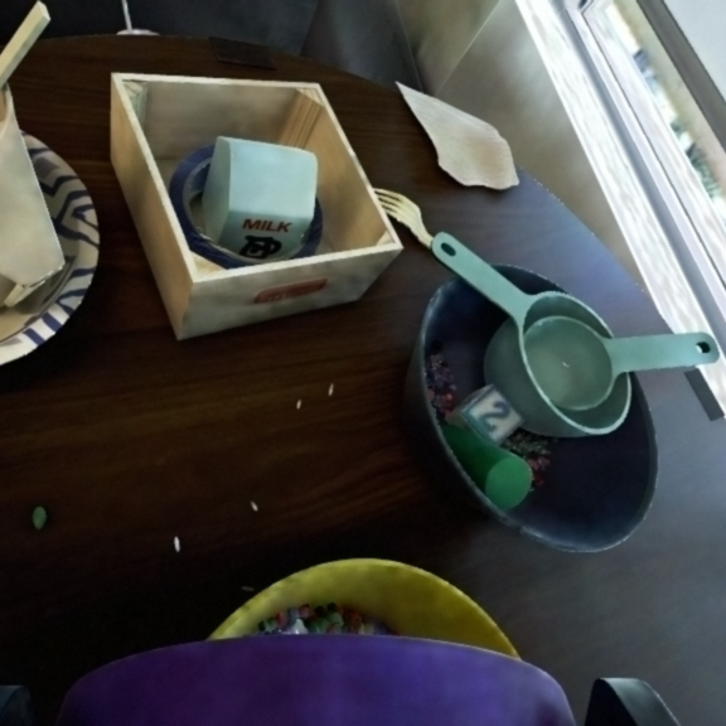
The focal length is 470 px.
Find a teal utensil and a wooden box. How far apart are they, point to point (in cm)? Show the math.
Teal utensil: pixel (501, 369), depth ≈ 28.7 cm
Wooden box: pixel (154, 120), depth ≈ 28.2 cm
Gap in the image plane ≈ 25.7 cm
Depth gap = 28.7 − 28.2 = 0.5 cm
Straight-line distance = √(gap in the image plane² + depth gap²) = √(25.7² + 0.5²) = 25.7 cm
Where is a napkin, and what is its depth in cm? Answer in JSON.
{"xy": [484, 163], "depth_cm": 44.7}
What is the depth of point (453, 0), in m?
1.289
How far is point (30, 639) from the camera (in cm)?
19.7
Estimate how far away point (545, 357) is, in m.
0.331
